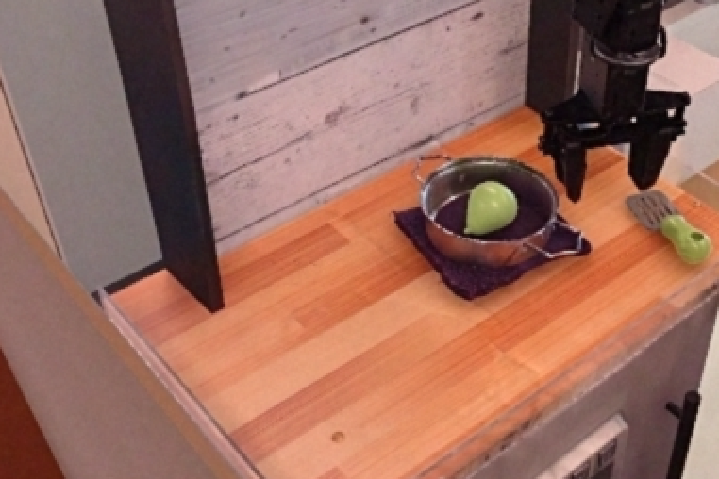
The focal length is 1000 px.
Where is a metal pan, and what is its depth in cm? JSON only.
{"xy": [463, 181], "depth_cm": 73.8}
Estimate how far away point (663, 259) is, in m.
0.707
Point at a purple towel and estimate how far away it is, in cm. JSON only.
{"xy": [472, 278], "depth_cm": 67.1}
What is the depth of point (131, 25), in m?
0.556
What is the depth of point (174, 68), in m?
0.546
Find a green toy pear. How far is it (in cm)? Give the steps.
Pixel: (485, 202)
Endpoints: (468, 206), (516, 212)
Apparent span = sqrt((516 - 468)^2 + (212 - 206)^2) = 48 px
Real span ≈ 3.4 cm
Distance = focal length * real span / apparent span = 1000 * 3.4 / 48 = 70.8 cm
